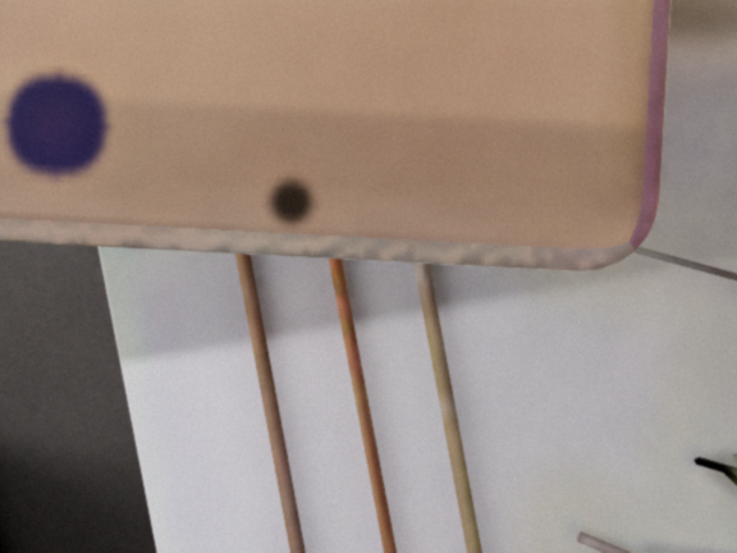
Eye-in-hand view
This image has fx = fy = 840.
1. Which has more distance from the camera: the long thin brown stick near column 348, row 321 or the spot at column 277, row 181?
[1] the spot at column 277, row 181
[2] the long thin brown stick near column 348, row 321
2
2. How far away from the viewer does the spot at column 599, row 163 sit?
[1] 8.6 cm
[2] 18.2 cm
1
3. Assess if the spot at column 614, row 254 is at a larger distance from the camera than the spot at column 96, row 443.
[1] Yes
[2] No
2
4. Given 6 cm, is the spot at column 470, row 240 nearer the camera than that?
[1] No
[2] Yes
1
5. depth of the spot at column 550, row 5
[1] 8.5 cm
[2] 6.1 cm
1
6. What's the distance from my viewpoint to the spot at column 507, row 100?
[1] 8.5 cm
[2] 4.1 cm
1
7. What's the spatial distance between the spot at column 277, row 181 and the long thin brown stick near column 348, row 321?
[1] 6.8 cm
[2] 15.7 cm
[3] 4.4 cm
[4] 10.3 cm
4
